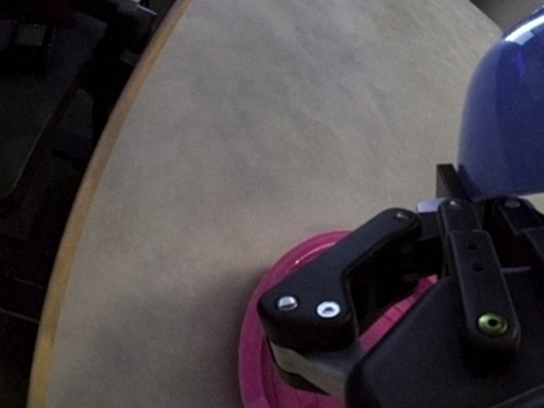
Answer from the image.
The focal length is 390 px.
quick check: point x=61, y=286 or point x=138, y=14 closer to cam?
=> Going with point x=61, y=286.
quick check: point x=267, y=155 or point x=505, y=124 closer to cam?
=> Going with point x=505, y=124.
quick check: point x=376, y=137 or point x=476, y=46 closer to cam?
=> Going with point x=376, y=137.
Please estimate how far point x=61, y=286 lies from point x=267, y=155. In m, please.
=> About 0.153m.
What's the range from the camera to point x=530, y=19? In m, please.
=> I'd estimate 0.106m.
